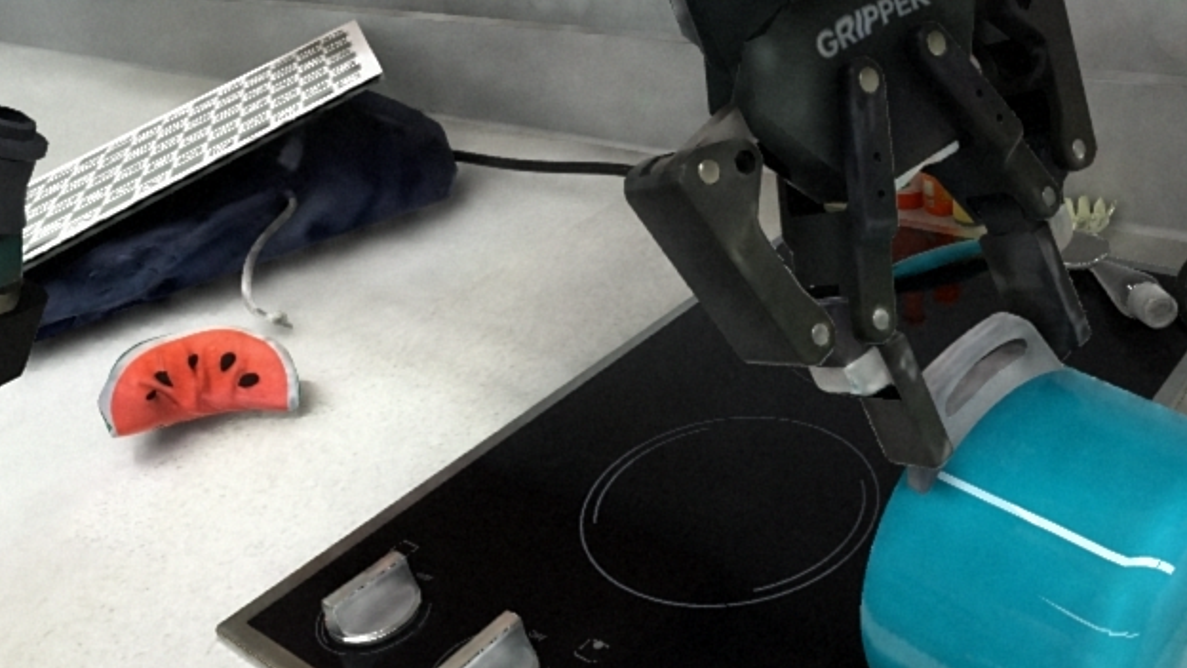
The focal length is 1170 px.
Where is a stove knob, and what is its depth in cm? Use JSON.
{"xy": [377, 590], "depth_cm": 50.5}
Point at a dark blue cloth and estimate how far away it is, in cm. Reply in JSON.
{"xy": [381, 164], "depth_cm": 89.2}
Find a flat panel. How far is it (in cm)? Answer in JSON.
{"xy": [343, 59], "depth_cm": 100.6}
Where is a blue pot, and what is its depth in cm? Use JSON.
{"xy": [1011, 602], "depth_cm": 28.9}
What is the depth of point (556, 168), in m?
0.933
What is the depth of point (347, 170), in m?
0.861
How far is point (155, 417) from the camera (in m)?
0.645
